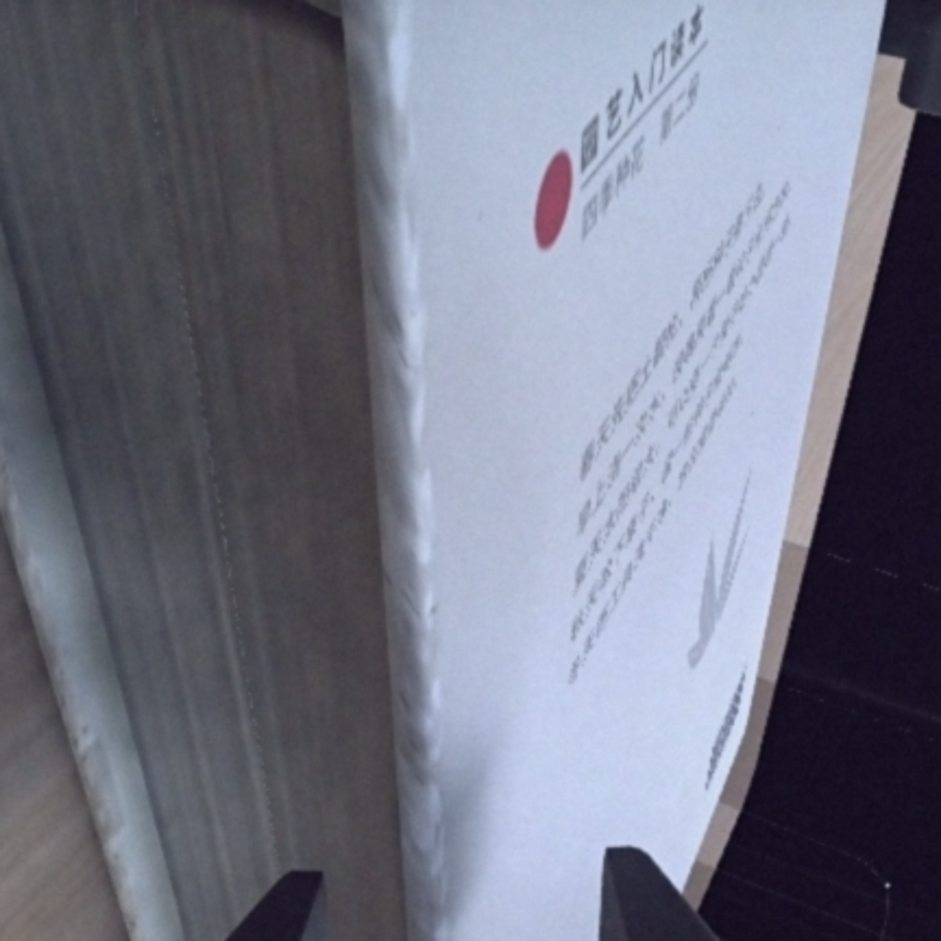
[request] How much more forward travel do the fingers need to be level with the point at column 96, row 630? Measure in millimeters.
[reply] 17 millimeters
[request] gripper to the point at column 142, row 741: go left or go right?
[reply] left
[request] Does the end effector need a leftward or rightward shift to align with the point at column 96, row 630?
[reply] left
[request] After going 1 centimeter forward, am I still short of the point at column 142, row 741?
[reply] yes
